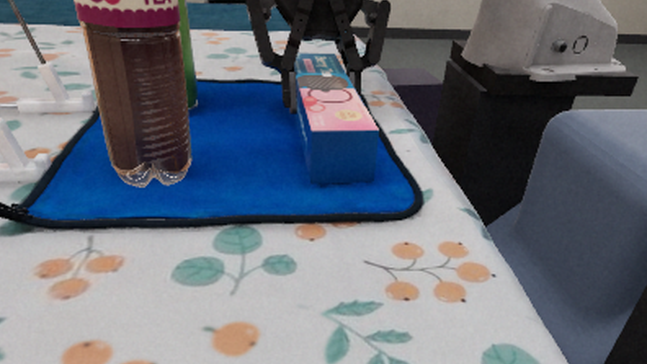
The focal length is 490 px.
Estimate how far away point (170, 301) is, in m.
0.283
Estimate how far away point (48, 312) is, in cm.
26.9
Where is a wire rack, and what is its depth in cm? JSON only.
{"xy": [12, 149], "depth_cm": 36.0}
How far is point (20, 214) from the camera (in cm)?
32.0
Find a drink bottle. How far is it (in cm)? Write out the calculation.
Location: (118, 30)
Edge pixels: (88, 58), (181, 46)
Size in the image = √((181 − 88)² + (58 − 46)²) = 94 px
True size ≈ 5.8 cm
Distance = focal length × true size ÷ size in the image = 490 × 5.8 ÷ 94 = 30.2 cm
